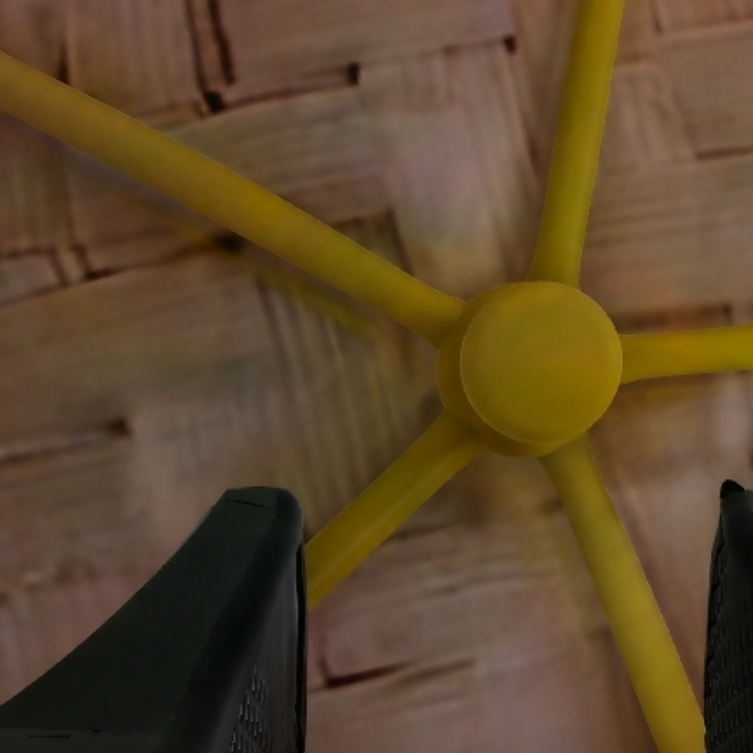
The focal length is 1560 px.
Looking at the image, how far left or right of the fingertips is pixel column 290, row 2 (millimetres)?
Answer: left: 19 mm
fingers -> pixel column 544, row 176: lateral, vertical, depth?
[A] right: 5 mm / down: 21 mm / forward: 38 mm
[B] right: 5 mm / up: 21 mm / forward: 38 mm
Answer: [B]
Pixel column 290, row 2: still ahead of the fingertips after they advance 20 mm in the direction they face?
[A] Yes
[B] No
Answer: [A]
How far should I advance the hand so its fingertips are level with pixel column 712, row 527?
[A] 24 mm
[B] 102 mm
[C] 49 mm
Answer: [A]
is pixel column 712, row 527 left of the jaws
[A] No
[B] Yes
Answer: [A]
